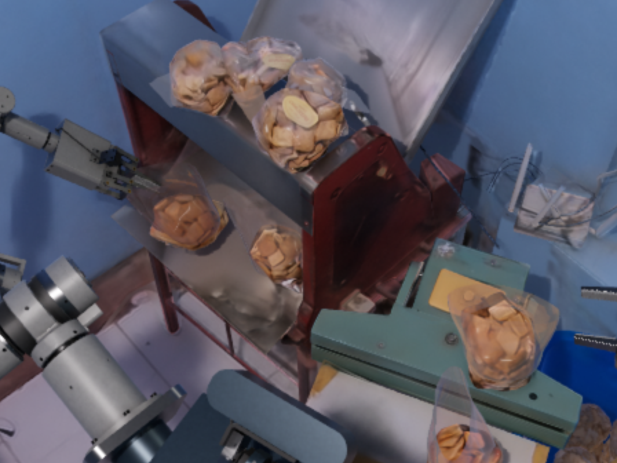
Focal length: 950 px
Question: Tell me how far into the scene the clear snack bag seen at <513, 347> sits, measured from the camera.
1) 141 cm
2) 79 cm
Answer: 1

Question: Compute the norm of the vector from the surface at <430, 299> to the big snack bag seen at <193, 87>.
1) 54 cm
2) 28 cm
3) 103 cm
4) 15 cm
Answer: 1

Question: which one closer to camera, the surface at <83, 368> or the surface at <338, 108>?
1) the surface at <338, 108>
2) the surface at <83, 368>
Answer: 2

